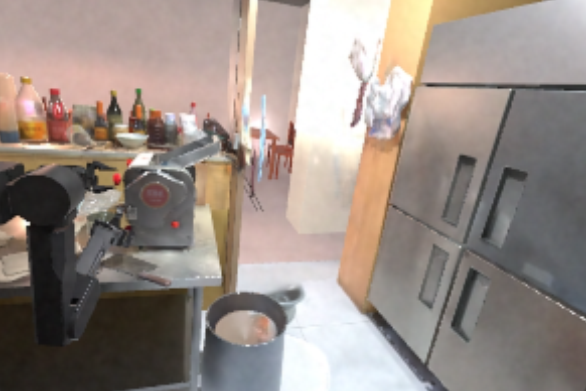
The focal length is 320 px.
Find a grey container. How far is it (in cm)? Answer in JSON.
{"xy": [234, 365], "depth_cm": 144.3}
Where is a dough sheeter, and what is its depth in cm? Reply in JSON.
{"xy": [162, 218], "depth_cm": 129.9}
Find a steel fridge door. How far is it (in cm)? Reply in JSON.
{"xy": [409, 250], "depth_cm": 190.3}
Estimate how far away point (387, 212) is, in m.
2.105
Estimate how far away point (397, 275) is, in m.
2.002
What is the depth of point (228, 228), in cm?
201.5
